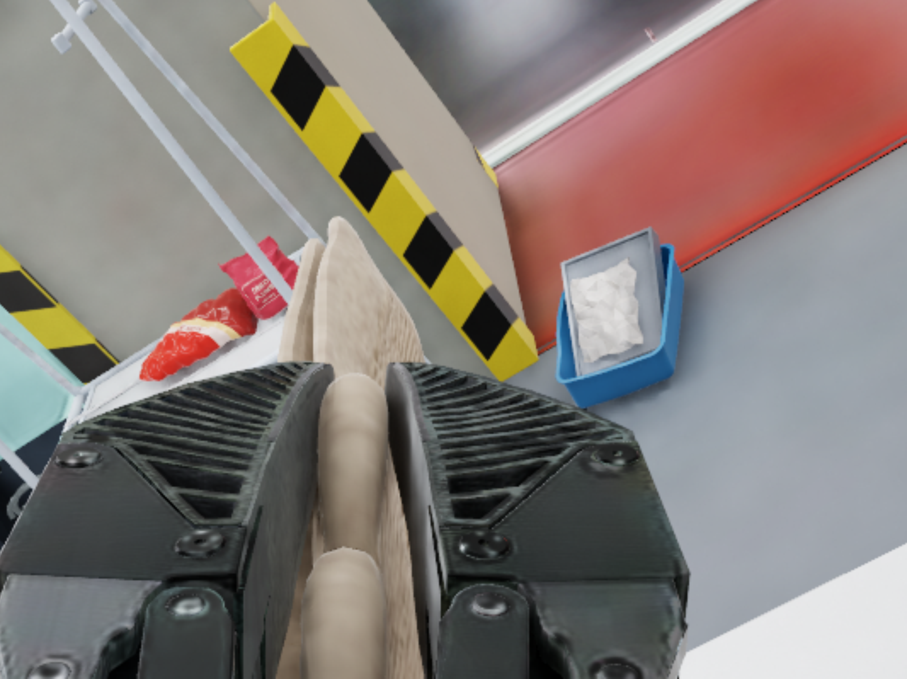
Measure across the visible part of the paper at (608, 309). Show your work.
Physical size: about 10.7 cm
Edge pixels: (575, 315), (637, 305)
Size in pixels = sqrt((637 - 575)^2 + (315 - 305)^2) = 63 px
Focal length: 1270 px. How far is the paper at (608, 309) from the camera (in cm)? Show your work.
Depth = focal length * physical size / size in pixels = 1270 * 10.7 / 63 = 215.7 cm
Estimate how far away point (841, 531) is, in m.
1.646
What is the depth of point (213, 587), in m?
0.124
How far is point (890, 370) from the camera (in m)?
1.796
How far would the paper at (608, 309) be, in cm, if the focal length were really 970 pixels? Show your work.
Depth = focal length * physical size / size in pixels = 970 * 10.7 / 63 = 164.7 cm
